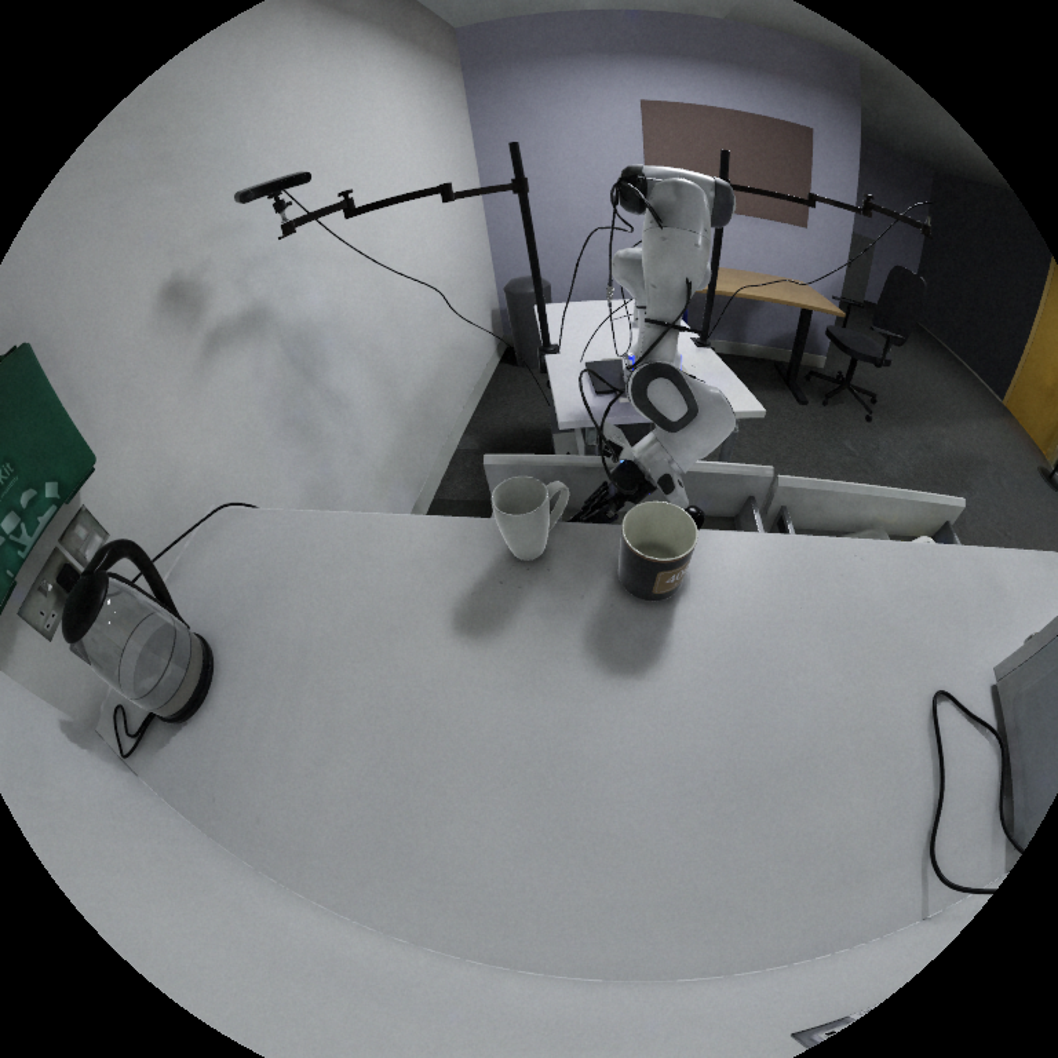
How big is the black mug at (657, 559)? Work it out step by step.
Real size ~ 12.1 cm
Opposite edges: (652, 600), (665, 503)
Size in pixels = sqrt((665 - 652)**2 + (600 - 503)**2) = 98 px
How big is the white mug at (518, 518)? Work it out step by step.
Real size ~ 9.0 cm
Opposite edges: (507, 543), (538, 480)
Size in pixels = sqrt((538 - 507)**2 + (543 - 480)**2) = 70 px
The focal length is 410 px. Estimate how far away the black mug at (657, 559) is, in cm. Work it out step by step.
Depth = focal length * real size / size in pixels = 410 * 12.1 / 98 = 50.6 cm
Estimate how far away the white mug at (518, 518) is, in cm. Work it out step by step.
Depth = focal length * real size / size in pixels = 410 * 9.0 / 70 = 52.7 cm
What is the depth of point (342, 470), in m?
1.26
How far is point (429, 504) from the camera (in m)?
1.94
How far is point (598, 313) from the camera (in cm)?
153.9
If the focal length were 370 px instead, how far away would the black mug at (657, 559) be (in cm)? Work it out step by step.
Depth = focal length * real size / size in pixels = 370 * 12.1 / 98 = 45.7 cm
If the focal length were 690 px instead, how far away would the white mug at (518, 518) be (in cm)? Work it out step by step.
Depth = focal length * real size / size in pixels = 690 * 9.0 / 70 = 88.7 cm
